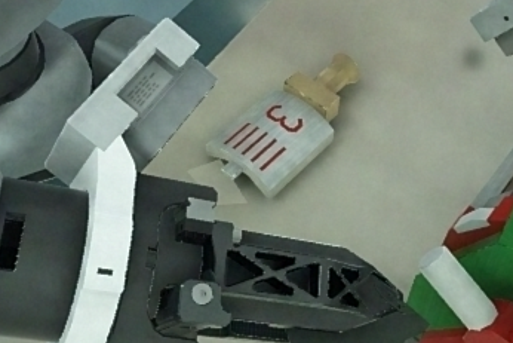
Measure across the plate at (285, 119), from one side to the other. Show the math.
Physical size ~ 5.1 cm
Opposite edges: (243, 114), (298, 172)
Apparent size = sqrt((298 - 243)**2 + (172 - 114)**2) = 80 px
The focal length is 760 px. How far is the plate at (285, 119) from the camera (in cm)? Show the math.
Distance from the camera = focal length * physical size / apparent size = 760 * 5.1 / 80 = 48.4 cm
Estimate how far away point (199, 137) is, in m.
0.468
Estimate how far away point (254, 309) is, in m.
0.245
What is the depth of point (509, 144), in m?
0.484
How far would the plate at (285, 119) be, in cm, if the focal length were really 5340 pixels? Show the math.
Distance from the camera = focal length * physical size / apparent size = 5340 * 5.1 / 80 = 340.4 cm
